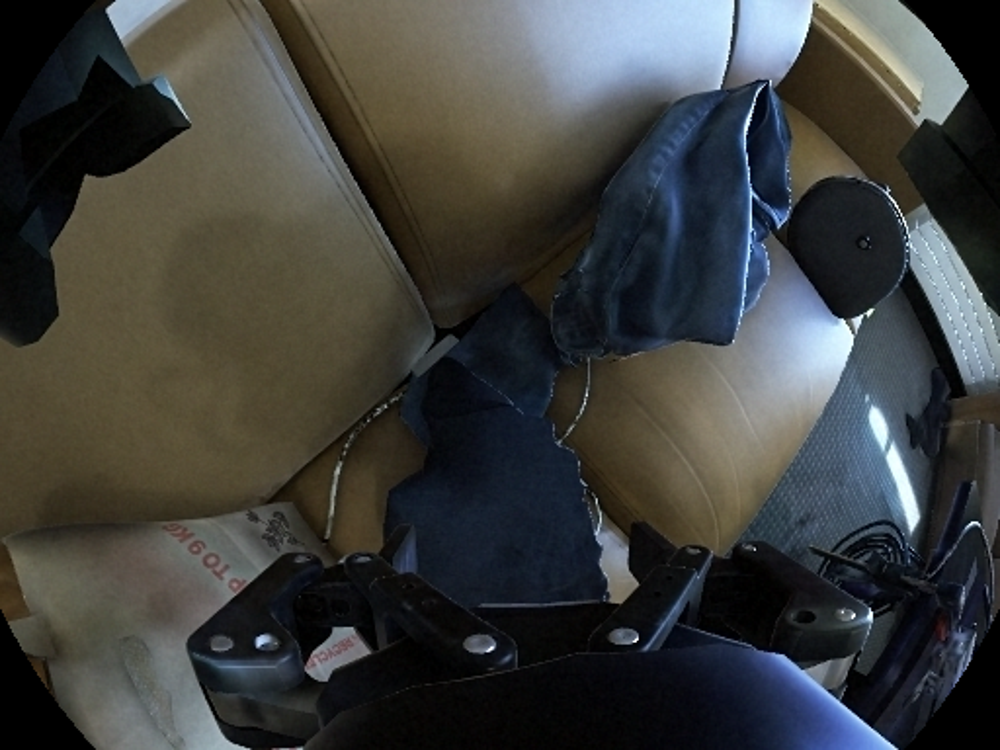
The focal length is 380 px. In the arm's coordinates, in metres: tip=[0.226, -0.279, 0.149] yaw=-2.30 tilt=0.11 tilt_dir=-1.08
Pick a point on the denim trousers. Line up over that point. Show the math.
Denim trousers: at (721, 157)
Spot straight below the gripper: (501, 485)
Error right in the picture ≈ 0.200 m
Error up in the picture ≈ 0.290 m
Picture right, in the arm's axes = (cos(yaw), sin(yaw)) = (cos(-2.30), sin(-2.30)) = (-0.666, -0.746)
Picture up, in the arm's axes = (-sin(yaw), cos(yaw)) = (0.746, -0.666)
Move = error right · picture right + error up · picture up = 0.200 · (-0.666, -0.746) + 0.290 · (0.746, -0.666) = (0.083, -0.342) m
Goal = tip + move = (0.226, -0.279) + (0.083, -0.342) = (0.309, -0.621) m
Distance to move = √(0.083² + (-0.342)²) = 0.352 m
Already lined up (within 0.02 m)? 0.352 ≥ 0.02, so no
